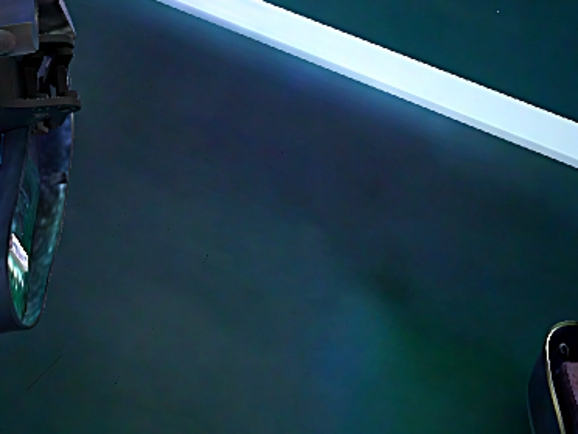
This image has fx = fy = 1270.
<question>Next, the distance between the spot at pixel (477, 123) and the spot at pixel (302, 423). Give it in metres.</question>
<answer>0.241 m.</answer>
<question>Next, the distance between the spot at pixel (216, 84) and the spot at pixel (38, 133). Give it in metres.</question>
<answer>0.254 m.</answer>
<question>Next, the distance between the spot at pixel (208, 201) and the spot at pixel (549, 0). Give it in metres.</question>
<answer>0.298 m.</answer>
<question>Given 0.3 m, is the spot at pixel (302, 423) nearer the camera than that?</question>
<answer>No.</answer>
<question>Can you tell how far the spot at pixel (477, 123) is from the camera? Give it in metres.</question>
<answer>0.744 m.</answer>
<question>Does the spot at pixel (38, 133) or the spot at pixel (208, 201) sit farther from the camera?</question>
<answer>The spot at pixel (208, 201).</answer>
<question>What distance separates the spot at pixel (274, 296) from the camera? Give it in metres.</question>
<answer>0.637 m.</answer>
